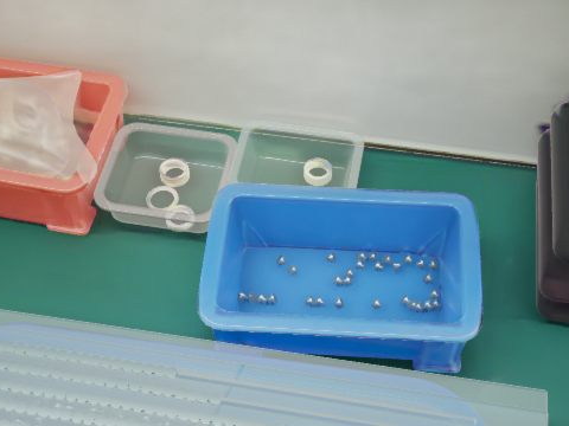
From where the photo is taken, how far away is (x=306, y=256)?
1.918 ft

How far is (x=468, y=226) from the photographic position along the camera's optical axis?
1.774 ft

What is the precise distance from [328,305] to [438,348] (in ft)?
0.23

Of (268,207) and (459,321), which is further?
(268,207)

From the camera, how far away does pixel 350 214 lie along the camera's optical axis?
0.56 m

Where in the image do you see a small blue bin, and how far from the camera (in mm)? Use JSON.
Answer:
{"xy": [337, 227], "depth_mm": 572}

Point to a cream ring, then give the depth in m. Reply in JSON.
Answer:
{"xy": [319, 181], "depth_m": 0.615}

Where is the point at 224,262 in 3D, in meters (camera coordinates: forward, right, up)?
(0.538, -0.033, -0.027)

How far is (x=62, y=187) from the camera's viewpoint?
56.3 cm

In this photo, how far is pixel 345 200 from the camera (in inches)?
21.80

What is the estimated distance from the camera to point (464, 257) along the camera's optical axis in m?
0.53

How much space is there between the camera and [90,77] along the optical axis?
24.24 inches

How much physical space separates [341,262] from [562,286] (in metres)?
0.13

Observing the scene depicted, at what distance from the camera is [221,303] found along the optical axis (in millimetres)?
526

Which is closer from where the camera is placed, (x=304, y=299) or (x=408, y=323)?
(x=408, y=323)

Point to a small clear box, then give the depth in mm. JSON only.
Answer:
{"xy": [116, 189], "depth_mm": 614}

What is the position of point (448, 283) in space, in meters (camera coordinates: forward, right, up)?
(0.552, 0.094, -0.040)

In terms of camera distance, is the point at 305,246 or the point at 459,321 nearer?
the point at 459,321

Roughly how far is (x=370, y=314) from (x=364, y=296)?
0.041 ft

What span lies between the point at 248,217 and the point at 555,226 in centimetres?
17.5
